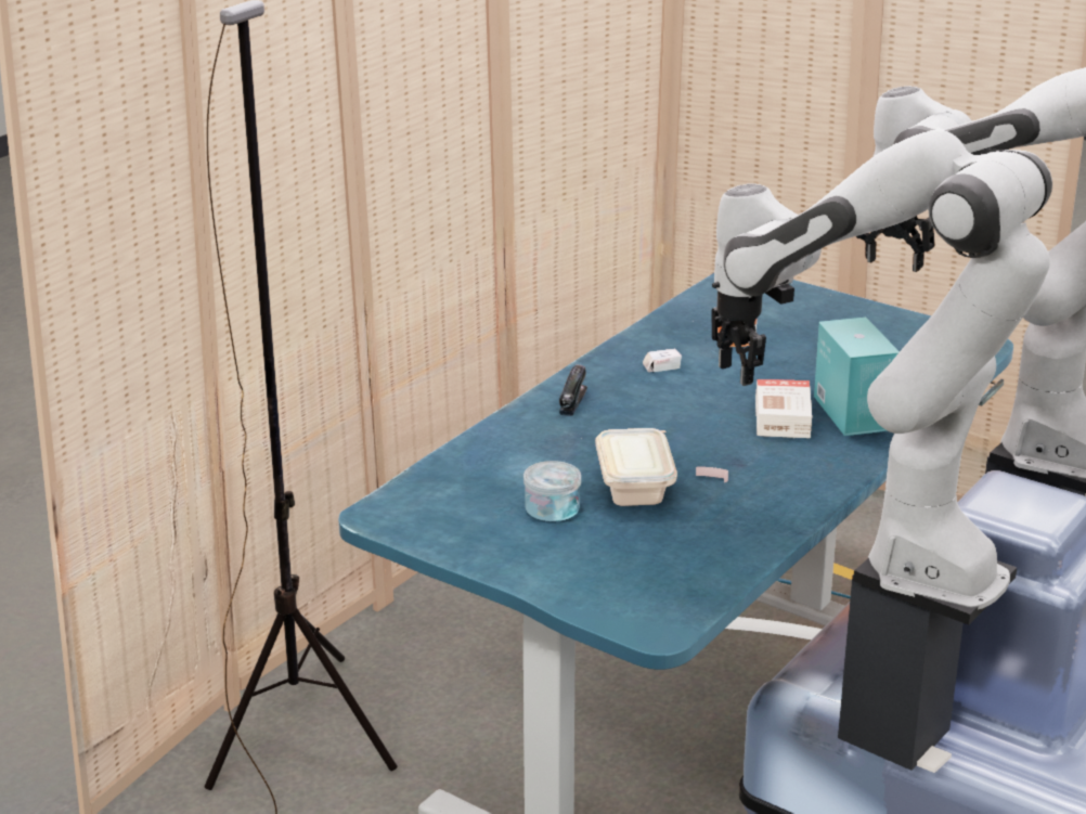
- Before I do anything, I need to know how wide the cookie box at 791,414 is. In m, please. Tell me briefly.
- 0.10 m
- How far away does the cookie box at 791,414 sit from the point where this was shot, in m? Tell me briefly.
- Approximately 3.30 m.
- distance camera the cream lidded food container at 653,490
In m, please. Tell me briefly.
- Somewhere near 3.08 m.
